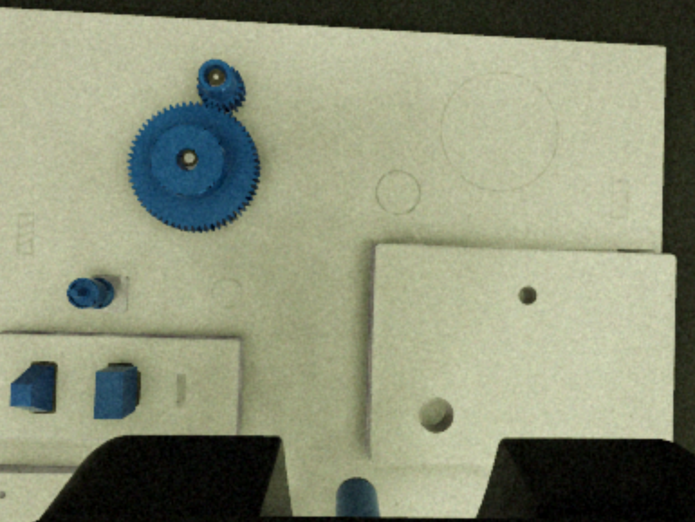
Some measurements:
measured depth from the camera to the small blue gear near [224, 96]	22.3 cm
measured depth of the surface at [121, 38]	23.7 cm
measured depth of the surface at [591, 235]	24.3 cm
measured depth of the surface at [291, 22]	25.0 cm
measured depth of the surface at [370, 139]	24.0 cm
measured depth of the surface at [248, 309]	22.9 cm
